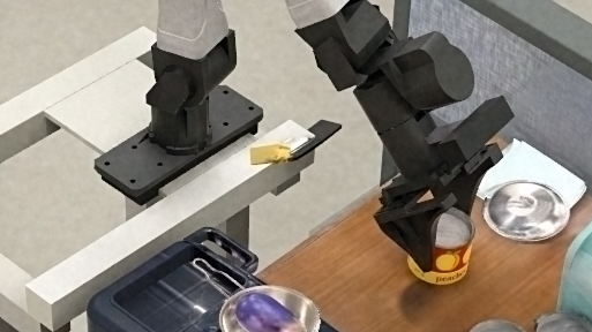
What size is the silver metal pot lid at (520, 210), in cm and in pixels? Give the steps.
Real size ≈ 9.6 cm
Opposite edges: (482, 210), (569, 210)
Apparent size = 569 - 482 = 87 px
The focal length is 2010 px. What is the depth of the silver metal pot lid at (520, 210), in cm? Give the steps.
Distance = focal length × real size / apparent size = 2010 × 9.6 / 87 = 221.8 cm
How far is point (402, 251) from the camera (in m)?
2.141
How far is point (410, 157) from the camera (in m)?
2.023
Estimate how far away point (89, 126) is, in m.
2.240
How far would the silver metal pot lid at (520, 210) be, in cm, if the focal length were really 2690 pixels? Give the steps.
Distance = focal length × real size / apparent size = 2690 × 9.6 / 87 = 296.8 cm
